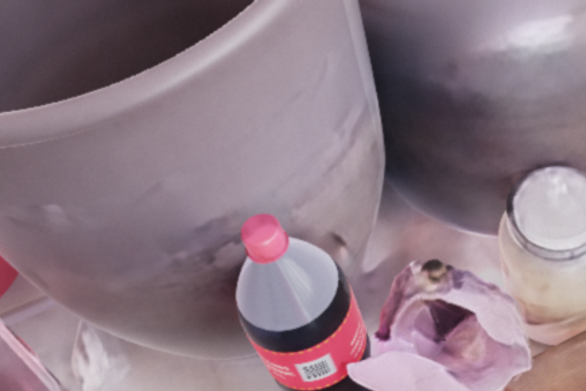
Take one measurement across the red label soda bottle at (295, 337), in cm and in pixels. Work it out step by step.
True span ≈ 10.0 cm
Endpoints: (261, 358), (356, 303)
Span in pixels = √((356 − 261)² + (358 − 303)²) = 110 px
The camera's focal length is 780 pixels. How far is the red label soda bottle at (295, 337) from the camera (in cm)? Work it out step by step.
Depth = focal length × true span / span in pixels = 780 × 10.0 / 110 = 70.9 cm
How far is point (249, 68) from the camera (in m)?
0.588
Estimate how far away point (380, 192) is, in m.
0.879
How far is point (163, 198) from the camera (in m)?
0.625
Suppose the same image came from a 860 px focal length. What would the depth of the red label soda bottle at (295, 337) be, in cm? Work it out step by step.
Depth = focal length × true span / span in pixels = 860 × 10.0 / 110 = 78.2 cm
